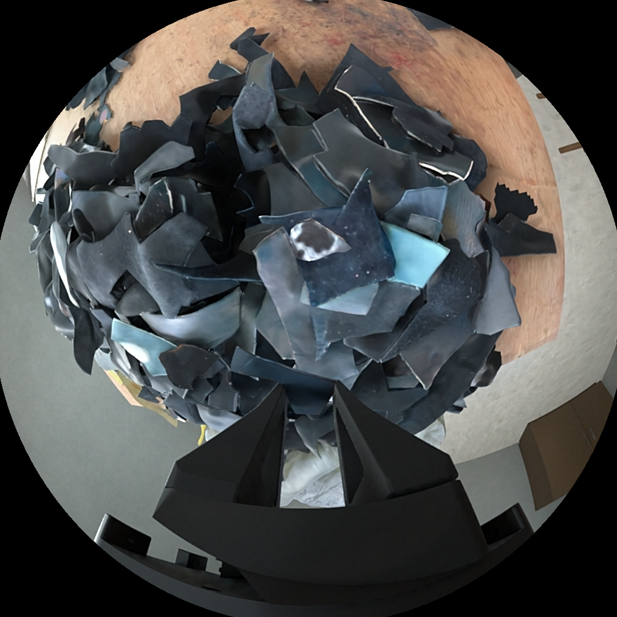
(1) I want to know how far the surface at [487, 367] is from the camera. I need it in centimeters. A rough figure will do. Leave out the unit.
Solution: 18
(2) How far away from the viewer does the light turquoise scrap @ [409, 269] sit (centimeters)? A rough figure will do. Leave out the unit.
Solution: 11
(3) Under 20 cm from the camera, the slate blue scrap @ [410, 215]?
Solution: Yes.
